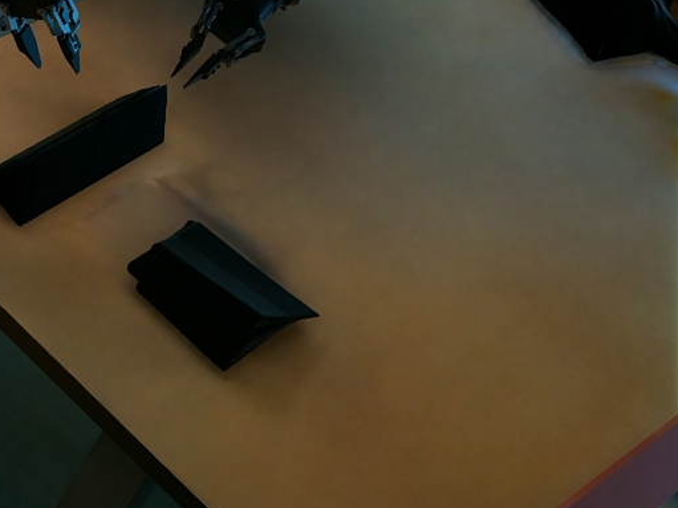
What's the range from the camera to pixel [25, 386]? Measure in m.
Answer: 5.10 meters.
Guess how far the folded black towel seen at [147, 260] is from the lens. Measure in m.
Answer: 4.15 meters.
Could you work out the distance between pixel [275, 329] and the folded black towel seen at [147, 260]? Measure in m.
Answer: 0.17 meters.
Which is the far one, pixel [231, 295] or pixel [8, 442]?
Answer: Pixel [8, 442].
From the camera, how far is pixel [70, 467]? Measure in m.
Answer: 5.03 meters.
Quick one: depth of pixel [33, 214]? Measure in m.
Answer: 4.15 meters.
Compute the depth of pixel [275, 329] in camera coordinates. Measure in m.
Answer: 4.14 meters.
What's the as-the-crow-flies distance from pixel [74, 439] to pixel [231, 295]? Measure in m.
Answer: 1.04 meters.
